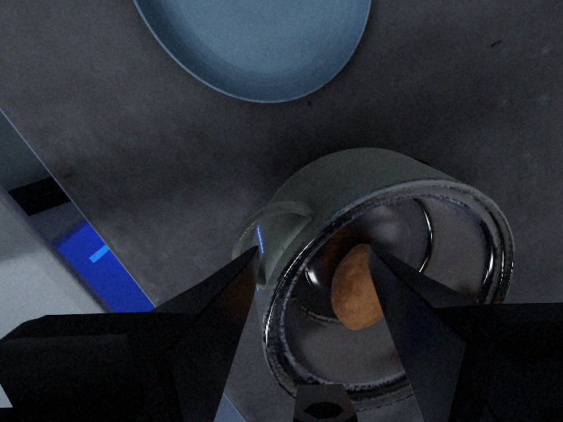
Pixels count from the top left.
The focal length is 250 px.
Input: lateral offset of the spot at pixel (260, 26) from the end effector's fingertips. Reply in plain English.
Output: That's 4.5 cm left.
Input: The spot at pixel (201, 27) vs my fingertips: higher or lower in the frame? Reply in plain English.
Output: The spot at pixel (201, 27) is higher in the frame.
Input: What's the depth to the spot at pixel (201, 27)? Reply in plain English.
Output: The spot at pixel (201, 27) sits about 22.2 cm away.
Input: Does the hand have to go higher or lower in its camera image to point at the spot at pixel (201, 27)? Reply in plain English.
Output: Nudge it up.
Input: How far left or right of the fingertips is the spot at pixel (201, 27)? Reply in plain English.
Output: For the spot at pixel (201, 27): 9.5 cm left.
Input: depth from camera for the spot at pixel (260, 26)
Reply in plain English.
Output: 23.4 cm from the camera.
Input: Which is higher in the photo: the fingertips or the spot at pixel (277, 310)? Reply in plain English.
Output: The fingertips are higher in the photo.
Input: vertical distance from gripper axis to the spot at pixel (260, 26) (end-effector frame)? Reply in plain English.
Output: You need 14.4 cm up.
